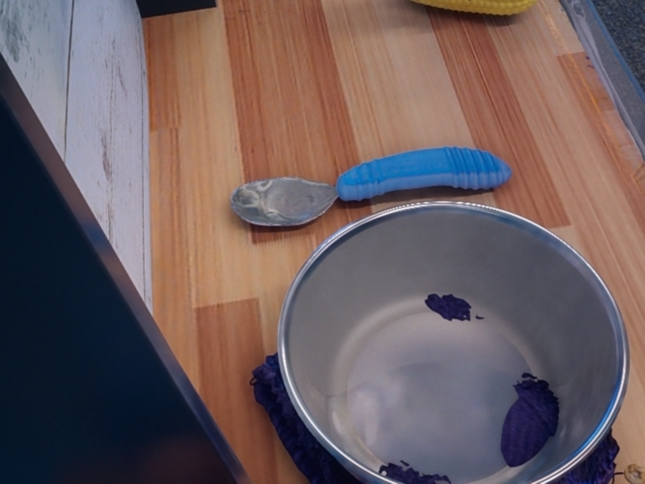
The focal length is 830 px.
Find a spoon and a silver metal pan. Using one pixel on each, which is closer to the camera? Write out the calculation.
Spoon: pixel (463, 171), depth ≈ 38.7 cm
Silver metal pan: pixel (386, 397), depth ≈ 32.0 cm
Comparison: 32.0 < 38.7
Closer: silver metal pan
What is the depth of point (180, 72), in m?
0.472
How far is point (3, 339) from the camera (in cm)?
17.7
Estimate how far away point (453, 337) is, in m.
0.334
